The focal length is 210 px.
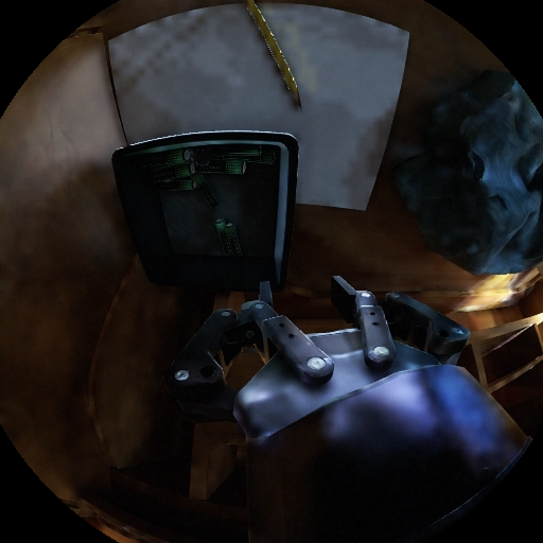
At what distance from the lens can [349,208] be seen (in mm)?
237

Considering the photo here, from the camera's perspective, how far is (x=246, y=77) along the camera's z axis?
13.1 centimetres

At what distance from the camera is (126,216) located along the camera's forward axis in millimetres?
184

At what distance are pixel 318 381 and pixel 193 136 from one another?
0.18m

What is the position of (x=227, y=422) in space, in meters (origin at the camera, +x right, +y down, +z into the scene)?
(-0.039, 0.133, 0.154)

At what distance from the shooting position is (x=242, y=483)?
176mm

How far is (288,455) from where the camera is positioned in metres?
0.03

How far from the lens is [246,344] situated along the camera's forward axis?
115mm

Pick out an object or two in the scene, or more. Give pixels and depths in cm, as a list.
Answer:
- battery [206,193]: 20.9 cm
- pencil [290,84]: 13.2 cm

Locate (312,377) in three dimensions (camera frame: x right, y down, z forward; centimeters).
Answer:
(1.3, 3.4, 6.2)

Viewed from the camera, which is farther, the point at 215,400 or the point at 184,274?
the point at 184,274

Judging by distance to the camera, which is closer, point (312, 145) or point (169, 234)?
point (312, 145)

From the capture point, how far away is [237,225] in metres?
0.24

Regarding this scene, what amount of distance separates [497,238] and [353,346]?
0.716ft

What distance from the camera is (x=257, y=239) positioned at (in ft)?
0.84

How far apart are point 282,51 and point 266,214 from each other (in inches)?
6.82

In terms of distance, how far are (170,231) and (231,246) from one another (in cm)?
8.5

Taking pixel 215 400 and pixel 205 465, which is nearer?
pixel 215 400
